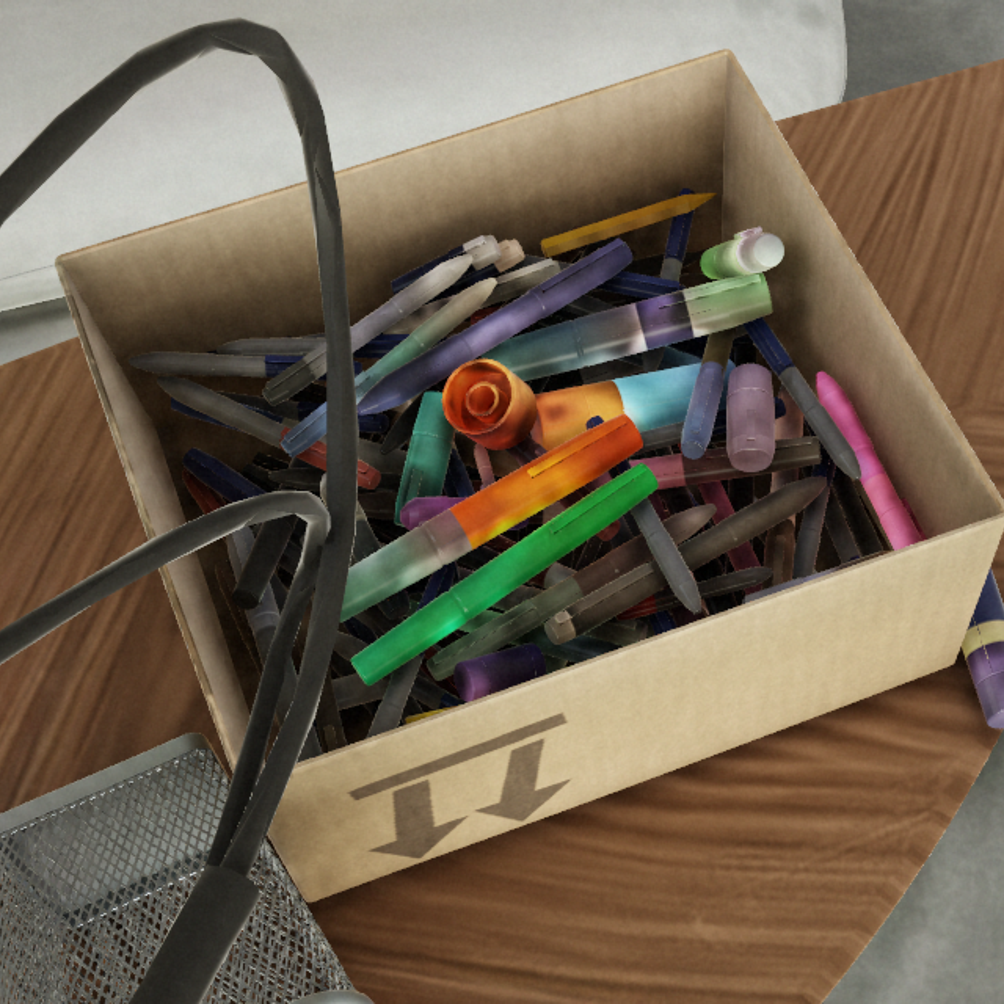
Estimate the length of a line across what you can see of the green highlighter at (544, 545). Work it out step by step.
Physical size ≈ 11.1 cm
Edge pixels: (357, 674), (652, 472)
Size in pixels = √((652 − 357)² + (674 − 472)²) = 358 px
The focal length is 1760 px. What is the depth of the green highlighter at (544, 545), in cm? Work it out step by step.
Depth = focal length × physical size / size in pixels = 1760 × 11.1 / 358 = 54.6 cm
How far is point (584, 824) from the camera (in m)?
0.58
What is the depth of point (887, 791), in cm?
58.0
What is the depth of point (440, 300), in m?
0.61
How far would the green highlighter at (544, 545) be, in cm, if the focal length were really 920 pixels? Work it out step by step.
Depth = focal length × physical size / size in pixels = 920 × 11.1 / 358 = 28.5 cm
